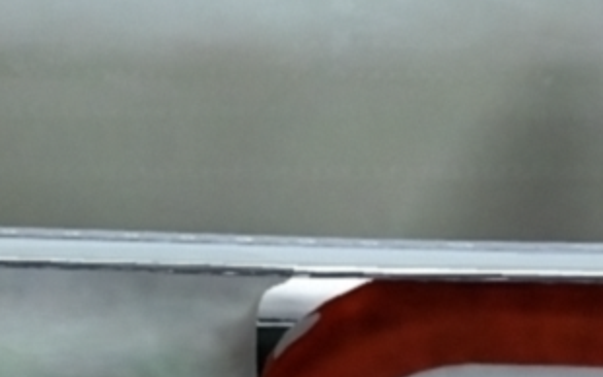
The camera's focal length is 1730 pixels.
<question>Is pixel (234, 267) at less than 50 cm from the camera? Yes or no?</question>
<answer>yes</answer>
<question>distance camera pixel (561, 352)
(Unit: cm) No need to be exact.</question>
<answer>24</answer>
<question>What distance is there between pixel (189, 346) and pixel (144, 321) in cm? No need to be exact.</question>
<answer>1</answer>
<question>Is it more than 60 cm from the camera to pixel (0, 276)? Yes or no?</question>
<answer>no</answer>
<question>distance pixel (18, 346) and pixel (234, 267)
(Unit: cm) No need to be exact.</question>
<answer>3</answer>
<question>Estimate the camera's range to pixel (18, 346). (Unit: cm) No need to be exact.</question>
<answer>24</answer>
